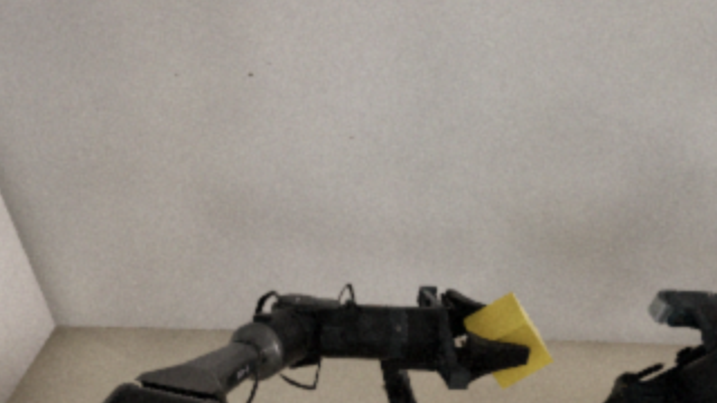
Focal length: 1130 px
Q: How far is the yellow cube @ <489, 319> from where the picture was taken?
A: ~1.19 metres
Q: How far is pixel <433, 130> from where the picture was taken?
A: ~1.31 metres
Q: How far is pixel <417, 276> from where the picture was taken?
A: ~1.44 metres
Q: How far is pixel <227, 375> from where the picture was taken?
A: ~0.98 metres
